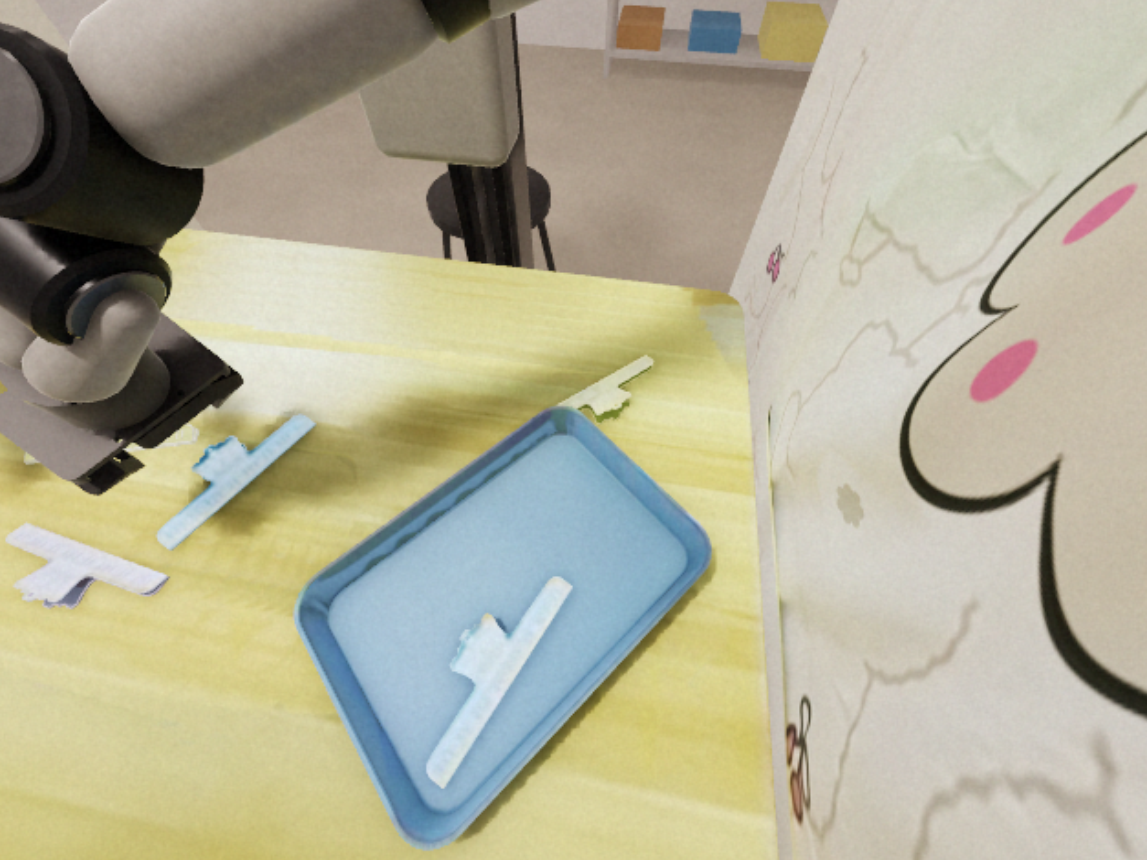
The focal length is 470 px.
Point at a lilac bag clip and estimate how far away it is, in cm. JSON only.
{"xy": [74, 577], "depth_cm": 36.1}
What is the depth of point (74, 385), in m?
0.23
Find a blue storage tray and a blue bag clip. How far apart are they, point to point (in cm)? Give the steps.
Blue storage tray: at (566, 496), depth ≈ 41.1 cm
Blue bag clip: at (227, 469), depth ≈ 41.6 cm
Offset across the image ≈ 30.1 cm
Depth offset = 41.6 - 41.1 = 0.5 cm
Total distance = √(offset across the image² + depth offset²) = √(30.1² + 0.5²) = 30.1 cm
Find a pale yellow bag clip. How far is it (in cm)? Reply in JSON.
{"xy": [604, 392], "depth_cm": 46.5}
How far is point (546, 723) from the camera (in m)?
0.31
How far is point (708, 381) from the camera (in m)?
0.49
